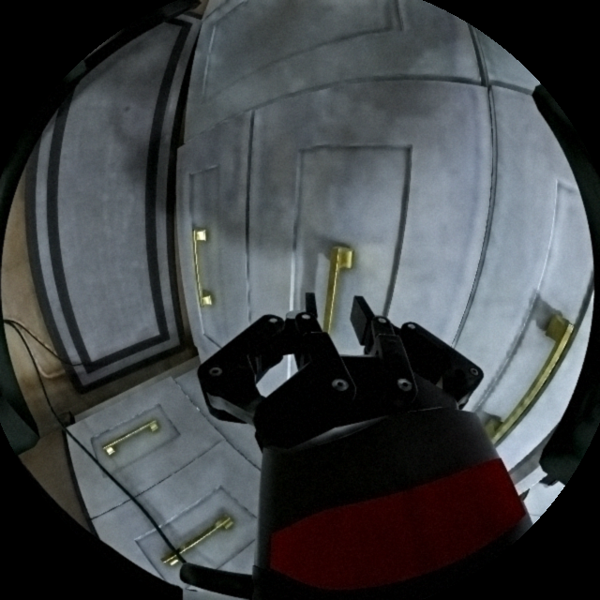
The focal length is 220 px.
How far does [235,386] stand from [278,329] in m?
0.045

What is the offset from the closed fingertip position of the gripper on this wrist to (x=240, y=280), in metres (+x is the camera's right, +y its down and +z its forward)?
(-0.119, -0.034, 0.171)

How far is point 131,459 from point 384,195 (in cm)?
62.3

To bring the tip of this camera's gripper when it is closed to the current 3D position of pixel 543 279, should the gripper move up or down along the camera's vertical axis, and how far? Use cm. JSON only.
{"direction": "up", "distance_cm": 2.0}

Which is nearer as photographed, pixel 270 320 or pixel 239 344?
pixel 239 344

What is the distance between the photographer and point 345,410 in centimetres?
7.0

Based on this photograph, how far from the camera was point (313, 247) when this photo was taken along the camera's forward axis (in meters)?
0.249

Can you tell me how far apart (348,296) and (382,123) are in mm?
184

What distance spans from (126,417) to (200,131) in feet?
2.190

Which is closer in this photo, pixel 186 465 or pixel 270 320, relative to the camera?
pixel 270 320

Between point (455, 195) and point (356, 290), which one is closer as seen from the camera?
point (455, 195)

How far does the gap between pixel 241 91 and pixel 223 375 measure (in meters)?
0.401

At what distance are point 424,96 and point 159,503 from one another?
0.664 metres

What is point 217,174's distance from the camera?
0.313 m

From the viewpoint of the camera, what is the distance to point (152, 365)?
609 mm

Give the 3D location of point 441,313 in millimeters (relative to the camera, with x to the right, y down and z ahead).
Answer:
(130, 12, 177)

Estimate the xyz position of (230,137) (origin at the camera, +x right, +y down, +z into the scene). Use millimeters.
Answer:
(-106, -247, 265)

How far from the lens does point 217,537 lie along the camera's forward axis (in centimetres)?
19.7

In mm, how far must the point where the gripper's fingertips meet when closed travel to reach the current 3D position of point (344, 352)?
116

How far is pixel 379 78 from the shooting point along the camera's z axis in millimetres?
139

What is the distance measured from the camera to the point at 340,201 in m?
0.211

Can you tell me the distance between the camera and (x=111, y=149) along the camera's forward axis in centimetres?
31.5

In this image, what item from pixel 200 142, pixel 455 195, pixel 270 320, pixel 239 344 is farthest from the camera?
pixel 200 142

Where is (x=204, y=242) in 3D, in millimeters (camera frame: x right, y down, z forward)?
(-181, -110, 390)

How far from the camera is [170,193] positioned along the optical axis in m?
0.500

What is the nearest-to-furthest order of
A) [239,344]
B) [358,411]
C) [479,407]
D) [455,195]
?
[358,411] → [239,344] → [455,195] → [479,407]

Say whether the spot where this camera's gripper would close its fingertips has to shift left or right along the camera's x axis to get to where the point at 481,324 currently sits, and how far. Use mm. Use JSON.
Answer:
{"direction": "right", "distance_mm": 136}
